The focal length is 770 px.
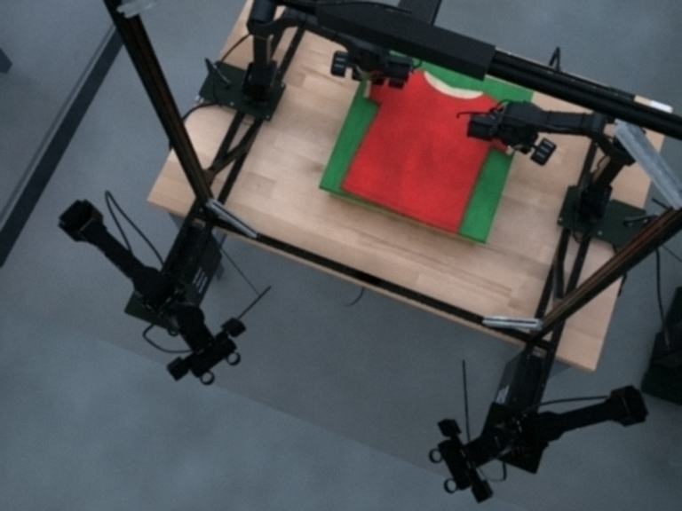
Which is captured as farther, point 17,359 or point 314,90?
point 17,359

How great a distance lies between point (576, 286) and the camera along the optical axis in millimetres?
1948

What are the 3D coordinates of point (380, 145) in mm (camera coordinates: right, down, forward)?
(100, -281, 1965)

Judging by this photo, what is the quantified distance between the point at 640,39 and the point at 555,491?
5.821 ft

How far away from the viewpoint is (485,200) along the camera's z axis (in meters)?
1.93

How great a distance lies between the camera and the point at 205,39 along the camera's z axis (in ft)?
9.97

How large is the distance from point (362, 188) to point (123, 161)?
129.9cm

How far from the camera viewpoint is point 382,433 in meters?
2.59

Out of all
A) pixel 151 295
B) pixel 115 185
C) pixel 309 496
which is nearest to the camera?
pixel 151 295

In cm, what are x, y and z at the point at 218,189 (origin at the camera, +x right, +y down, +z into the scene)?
(-32.5, -17.5, 204.3)

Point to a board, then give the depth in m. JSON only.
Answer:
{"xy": [474, 221], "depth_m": 1.909}

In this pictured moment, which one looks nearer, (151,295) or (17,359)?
(151,295)

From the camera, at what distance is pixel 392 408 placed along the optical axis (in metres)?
2.61

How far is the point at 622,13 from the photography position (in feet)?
10.12

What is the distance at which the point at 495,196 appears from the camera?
192.9 centimetres

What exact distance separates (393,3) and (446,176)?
141.0cm

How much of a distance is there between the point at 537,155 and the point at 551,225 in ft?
0.77

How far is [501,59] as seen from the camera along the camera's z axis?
92.5 cm
